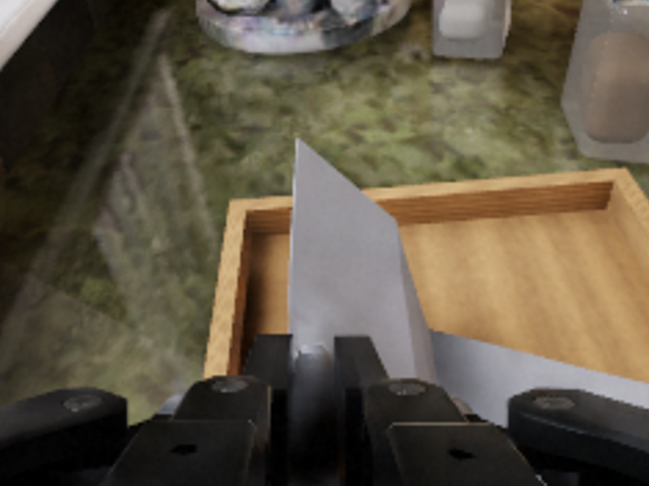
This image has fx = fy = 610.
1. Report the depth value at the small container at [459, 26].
38.9 cm.
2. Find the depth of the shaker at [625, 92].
28.8 cm.
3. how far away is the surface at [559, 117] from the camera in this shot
35.2 cm.
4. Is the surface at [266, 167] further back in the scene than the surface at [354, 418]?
Yes.
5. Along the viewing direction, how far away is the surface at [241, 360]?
24.3 cm.
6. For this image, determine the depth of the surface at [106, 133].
38.2 cm.
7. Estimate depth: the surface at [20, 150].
37.4 cm.
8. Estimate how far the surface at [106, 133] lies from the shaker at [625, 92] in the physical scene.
29.7 cm.
